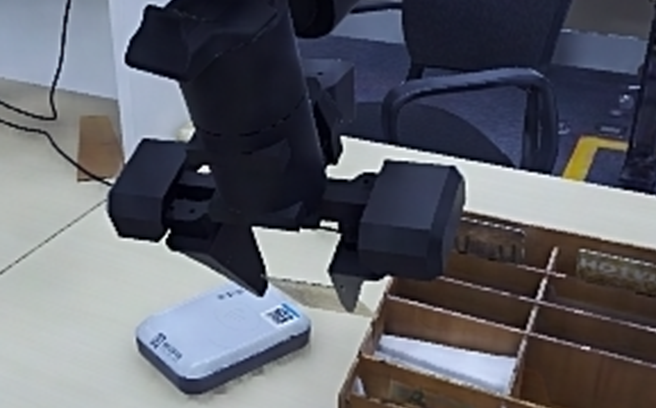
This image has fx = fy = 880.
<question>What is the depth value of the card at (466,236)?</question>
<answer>about 626 millimeters</answer>
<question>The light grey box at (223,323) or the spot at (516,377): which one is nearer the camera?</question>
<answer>the spot at (516,377)</answer>
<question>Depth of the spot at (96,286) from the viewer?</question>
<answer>about 793 millimeters</answer>
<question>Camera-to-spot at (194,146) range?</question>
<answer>about 415 millimeters</answer>
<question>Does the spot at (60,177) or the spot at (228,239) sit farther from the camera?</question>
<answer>the spot at (60,177)</answer>
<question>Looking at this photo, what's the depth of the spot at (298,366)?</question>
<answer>about 702 millimeters</answer>
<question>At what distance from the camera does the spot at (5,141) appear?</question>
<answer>about 1074 millimeters</answer>
